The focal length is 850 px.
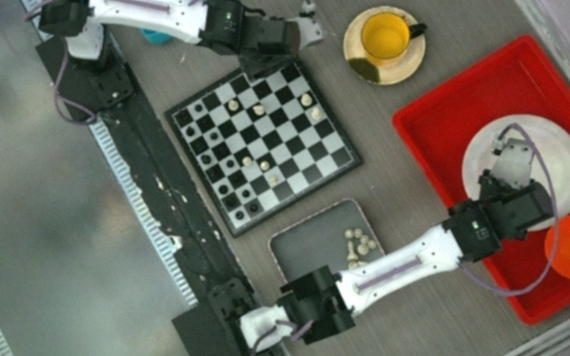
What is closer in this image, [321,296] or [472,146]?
[321,296]

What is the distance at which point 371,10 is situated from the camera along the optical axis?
164.0 centimetres

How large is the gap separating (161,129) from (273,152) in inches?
9.08

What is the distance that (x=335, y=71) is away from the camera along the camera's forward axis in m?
1.652

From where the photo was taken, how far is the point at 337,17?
5.455 feet

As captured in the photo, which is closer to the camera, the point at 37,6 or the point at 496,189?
the point at 37,6

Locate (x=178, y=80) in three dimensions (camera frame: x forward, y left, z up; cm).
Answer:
(167.7, 21.1, 19.3)

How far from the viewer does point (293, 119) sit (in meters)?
1.630

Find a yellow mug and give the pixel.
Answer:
[385, 47]

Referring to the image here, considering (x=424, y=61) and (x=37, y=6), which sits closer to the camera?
(x=37, y=6)

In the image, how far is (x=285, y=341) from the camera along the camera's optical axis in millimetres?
1606

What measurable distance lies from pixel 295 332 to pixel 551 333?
596 millimetres

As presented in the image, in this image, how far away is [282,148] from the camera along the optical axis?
1.626 metres

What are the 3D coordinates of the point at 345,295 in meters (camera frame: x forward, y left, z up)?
(1.169, -0.081, -0.159)

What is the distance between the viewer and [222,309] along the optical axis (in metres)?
1.597

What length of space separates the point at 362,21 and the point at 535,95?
349mm

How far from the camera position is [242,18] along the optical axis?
1.354 metres

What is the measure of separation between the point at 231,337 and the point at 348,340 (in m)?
0.228
